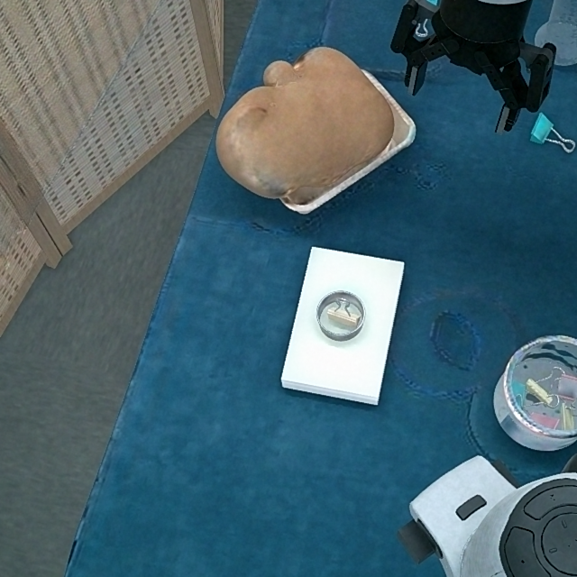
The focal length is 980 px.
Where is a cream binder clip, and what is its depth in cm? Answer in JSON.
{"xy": [346, 317], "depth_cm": 100.6}
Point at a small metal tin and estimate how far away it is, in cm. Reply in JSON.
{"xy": [351, 298], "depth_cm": 102.3}
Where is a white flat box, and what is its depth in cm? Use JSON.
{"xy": [329, 372], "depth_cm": 100.1}
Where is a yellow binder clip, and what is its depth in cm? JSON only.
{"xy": [534, 386], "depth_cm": 99.6}
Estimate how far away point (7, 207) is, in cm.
169.4
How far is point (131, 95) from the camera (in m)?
1.785
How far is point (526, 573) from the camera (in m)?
0.510
